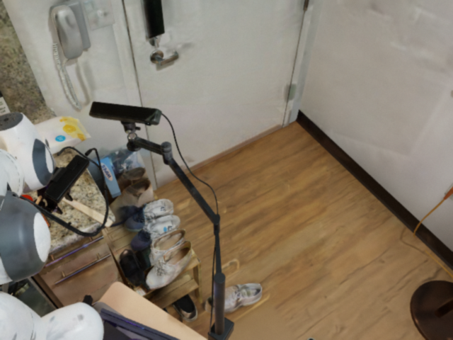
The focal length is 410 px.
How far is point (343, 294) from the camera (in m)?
2.074
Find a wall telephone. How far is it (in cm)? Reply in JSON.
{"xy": [67, 29], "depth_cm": 139.0}
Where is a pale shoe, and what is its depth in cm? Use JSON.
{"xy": [175, 257], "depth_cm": 166.9}
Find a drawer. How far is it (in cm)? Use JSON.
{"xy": [76, 270], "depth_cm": 142.7}
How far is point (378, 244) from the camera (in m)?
2.252
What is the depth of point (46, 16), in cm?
140.3
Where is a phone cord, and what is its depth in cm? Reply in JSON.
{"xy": [73, 102], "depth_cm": 166.9}
